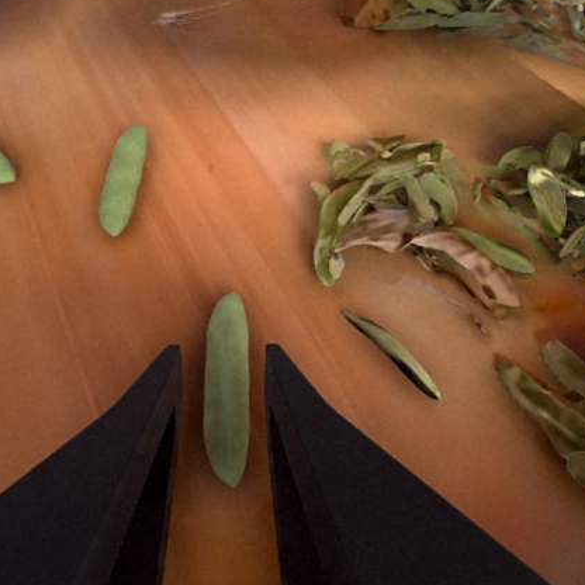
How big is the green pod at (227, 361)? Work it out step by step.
True size ≈ 5.2 cm
Edge pixels: (227, 295), (227, 483)
Size in pixels = 483 - 295 = 188 px
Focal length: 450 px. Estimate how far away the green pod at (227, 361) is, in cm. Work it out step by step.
Distance = focal length · true size / size in pixels = 450 · 5.2 / 188 = 12.4 cm
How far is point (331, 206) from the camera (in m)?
0.153
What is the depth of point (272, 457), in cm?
9.9
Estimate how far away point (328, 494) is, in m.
0.055
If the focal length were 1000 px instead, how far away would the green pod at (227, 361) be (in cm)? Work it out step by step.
Distance = focal length · true size / size in pixels = 1000 · 5.2 / 188 = 27.7 cm
